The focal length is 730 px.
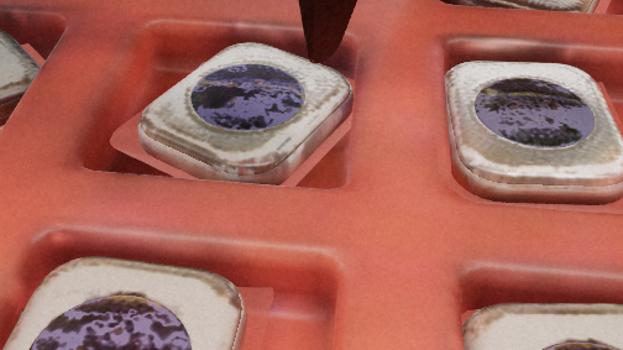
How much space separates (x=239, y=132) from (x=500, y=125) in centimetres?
5.6

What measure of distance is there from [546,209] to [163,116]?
82 millimetres

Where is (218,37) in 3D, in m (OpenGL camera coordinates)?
(-0.024, 0.035, -0.187)

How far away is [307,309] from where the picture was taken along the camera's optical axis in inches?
5.29

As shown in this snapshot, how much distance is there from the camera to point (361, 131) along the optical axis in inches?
6.07

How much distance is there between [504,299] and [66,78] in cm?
10.7

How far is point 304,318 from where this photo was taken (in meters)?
0.134

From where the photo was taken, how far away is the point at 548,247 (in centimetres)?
13.0

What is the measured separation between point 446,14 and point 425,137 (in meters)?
0.052

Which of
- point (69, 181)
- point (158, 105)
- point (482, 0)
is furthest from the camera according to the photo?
point (482, 0)

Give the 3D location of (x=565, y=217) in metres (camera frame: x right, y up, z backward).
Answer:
(0.047, -0.008, -0.136)

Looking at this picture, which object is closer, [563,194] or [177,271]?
[177,271]

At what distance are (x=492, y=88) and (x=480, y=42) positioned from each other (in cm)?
1.7

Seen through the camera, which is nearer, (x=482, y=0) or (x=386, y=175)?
(x=386, y=175)

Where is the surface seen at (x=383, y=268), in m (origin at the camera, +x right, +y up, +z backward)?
(0.012, -0.016, -0.126)

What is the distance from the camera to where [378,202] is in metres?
0.138

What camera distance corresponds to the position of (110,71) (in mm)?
169

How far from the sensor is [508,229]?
0.437 ft

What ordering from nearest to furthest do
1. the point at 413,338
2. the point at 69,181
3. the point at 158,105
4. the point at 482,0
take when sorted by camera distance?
the point at 413,338, the point at 69,181, the point at 158,105, the point at 482,0

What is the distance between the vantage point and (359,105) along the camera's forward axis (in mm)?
162

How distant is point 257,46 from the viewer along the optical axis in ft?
0.602

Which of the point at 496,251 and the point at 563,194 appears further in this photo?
the point at 563,194

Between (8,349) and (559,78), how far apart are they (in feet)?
0.433
